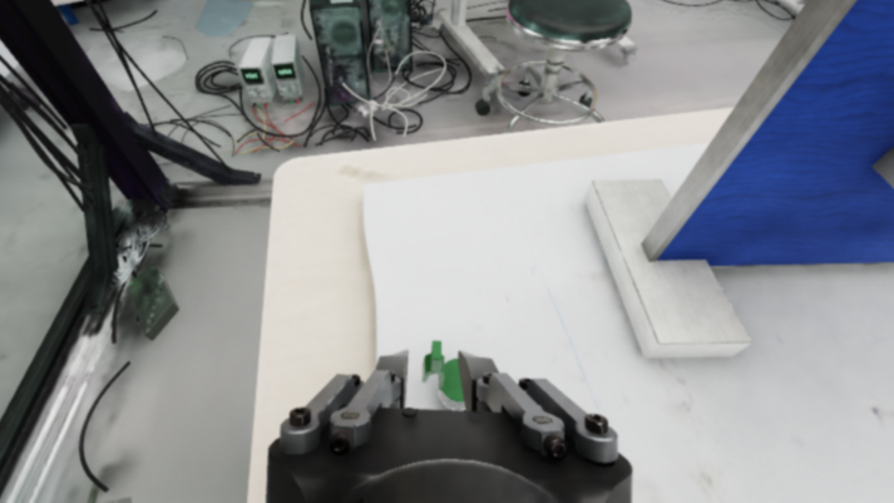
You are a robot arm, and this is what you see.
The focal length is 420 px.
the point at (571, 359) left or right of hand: right
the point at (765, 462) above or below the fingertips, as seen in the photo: below
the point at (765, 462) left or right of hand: right
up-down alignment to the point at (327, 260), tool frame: up by 0.037 m
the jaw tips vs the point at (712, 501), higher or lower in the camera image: higher
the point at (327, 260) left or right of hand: left
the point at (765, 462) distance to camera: 0.245 m
